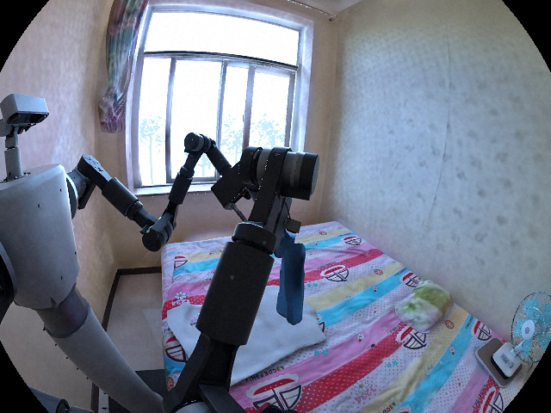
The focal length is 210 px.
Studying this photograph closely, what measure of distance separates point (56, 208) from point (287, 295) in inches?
23.49

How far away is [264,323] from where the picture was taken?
811 millimetres

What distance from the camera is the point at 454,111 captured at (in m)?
0.850

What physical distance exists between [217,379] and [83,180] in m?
0.759

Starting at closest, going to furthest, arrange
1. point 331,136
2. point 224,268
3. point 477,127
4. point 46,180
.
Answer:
point 224,268
point 46,180
point 477,127
point 331,136

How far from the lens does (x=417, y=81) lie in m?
1.029

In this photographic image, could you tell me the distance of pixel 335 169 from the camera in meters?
1.990

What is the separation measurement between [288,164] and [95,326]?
0.672 meters

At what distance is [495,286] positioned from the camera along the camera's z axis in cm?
65.0

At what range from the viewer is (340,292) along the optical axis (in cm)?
103.3

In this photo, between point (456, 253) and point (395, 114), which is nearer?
point (456, 253)

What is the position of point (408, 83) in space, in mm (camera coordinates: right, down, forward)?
(938, -871, 1102)

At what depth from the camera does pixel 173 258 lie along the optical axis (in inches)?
45.49

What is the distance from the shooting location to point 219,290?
193 mm

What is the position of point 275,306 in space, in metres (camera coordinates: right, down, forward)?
(-0.002, 0.464, 0.903)

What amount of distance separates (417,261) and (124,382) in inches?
67.87

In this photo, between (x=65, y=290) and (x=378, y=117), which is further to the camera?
(x=378, y=117)

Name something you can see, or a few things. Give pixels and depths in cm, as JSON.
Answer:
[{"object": "mottled green cushion", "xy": [421, 306], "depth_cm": 84.1}, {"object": "blue folded garment", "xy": [296, 277], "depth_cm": 51.6}]
